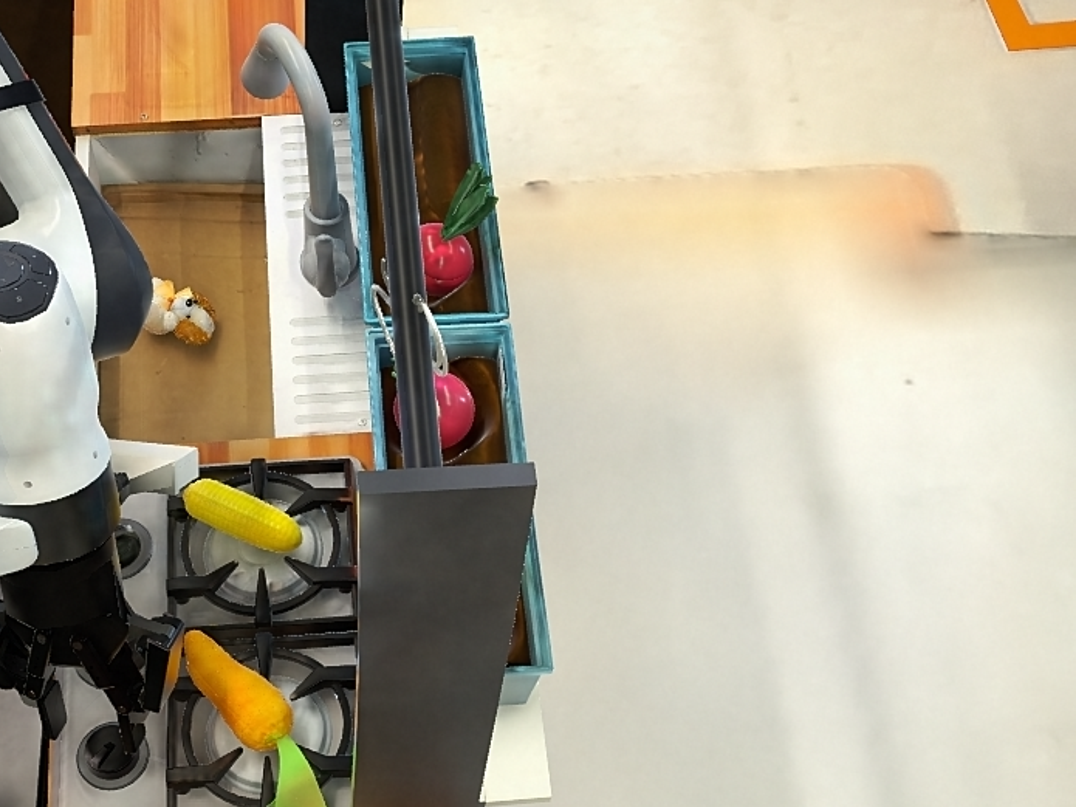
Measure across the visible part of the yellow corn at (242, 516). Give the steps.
Real size ≈ 3.2 cm
Edges: (234, 537), (252, 495)
Size in pixels = √((252 - 234)² + (537 - 495)²) = 46 px
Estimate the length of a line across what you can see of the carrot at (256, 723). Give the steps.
Real size ≈ 3.9 cm
Edges: (236, 736), (289, 705)
Size in pixels = √((289 - 236)² + (736 - 705)²) = 61 px
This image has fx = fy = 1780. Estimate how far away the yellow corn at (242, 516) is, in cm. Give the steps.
Distance = focal length · real size / size in pixels = 1780 · 3.2 / 46 = 123.8 cm
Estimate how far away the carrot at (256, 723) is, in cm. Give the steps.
Distance = focal length · real size / size in pixels = 1780 · 3.9 / 61 = 113.8 cm
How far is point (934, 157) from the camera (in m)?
2.280
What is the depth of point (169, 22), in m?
1.573
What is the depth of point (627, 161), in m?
2.257
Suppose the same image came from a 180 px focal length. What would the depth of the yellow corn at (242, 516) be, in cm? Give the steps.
Distance = focal length · real size / size in pixels = 180 · 3.2 / 46 = 12.5 cm
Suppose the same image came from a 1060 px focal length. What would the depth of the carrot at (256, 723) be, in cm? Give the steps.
Distance = focal length · real size / size in pixels = 1060 · 3.9 / 61 = 67.8 cm
